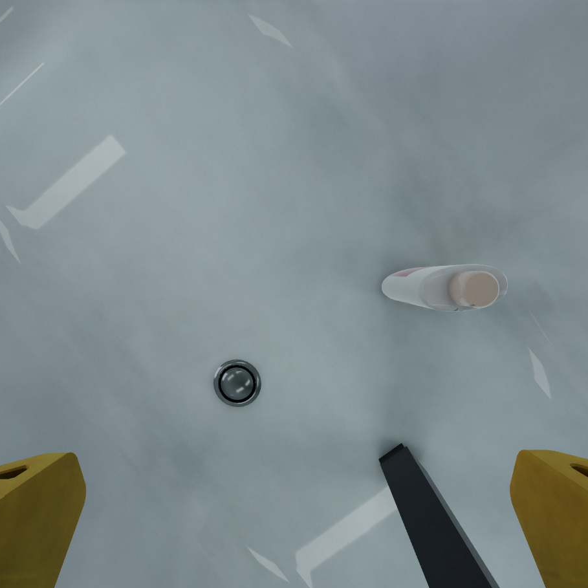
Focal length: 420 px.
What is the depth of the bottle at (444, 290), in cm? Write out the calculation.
True size: about 4.1 cm
Endpoints: (443, 265), (446, 311)
Size in the image = sqrt((446 - 443)^2 + (311 - 265)^2) = 46 px
Depth = focal length * true size / size in the image = 420 * 4.1 / 46 = 37.4 cm
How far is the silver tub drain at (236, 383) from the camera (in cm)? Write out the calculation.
True size: about 4.4 cm
Endpoints: (222, 376), (251, 391)
Size in the image = sqrt((251 - 222)^2 + (391 - 376)^2) = 33 px
Depth = focal length * true size / size in the image = 420 * 4.4 / 33 = 56.0 cm
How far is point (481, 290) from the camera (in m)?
0.327
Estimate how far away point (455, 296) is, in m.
0.346
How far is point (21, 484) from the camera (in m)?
0.077
